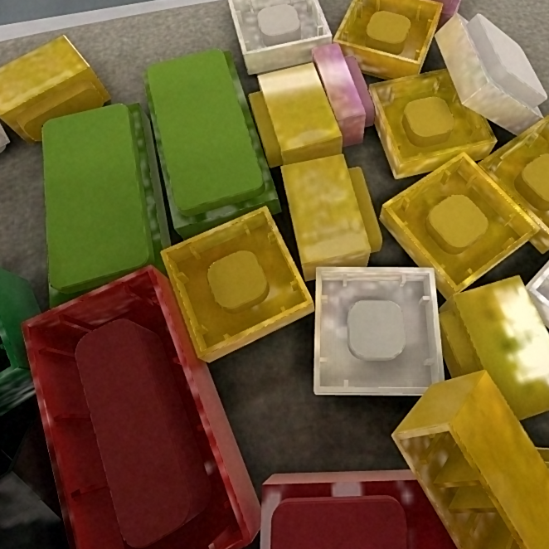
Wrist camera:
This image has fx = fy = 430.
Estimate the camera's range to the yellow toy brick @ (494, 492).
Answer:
0.077 meters
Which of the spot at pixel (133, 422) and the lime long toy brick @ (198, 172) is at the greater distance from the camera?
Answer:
the lime long toy brick @ (198, 172)
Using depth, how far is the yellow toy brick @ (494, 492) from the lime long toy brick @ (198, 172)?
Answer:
0.107 meters
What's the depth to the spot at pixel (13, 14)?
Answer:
1.339 meters
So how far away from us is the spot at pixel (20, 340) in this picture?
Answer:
0.113 meters
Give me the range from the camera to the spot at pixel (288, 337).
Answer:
0.126 meters
